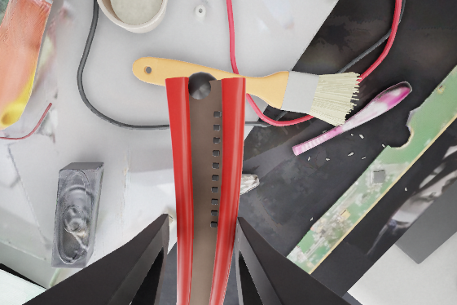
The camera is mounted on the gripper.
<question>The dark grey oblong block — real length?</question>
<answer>About 9.0 centimeters, I think.</answer>
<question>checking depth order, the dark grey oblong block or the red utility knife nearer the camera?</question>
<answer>the red utility knife</answer>
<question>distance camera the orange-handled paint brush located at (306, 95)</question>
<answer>Depth: 19.1 centimeters.</answer>
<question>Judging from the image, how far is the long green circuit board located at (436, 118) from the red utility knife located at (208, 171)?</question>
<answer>Around 24.9 centimeters.</answer>
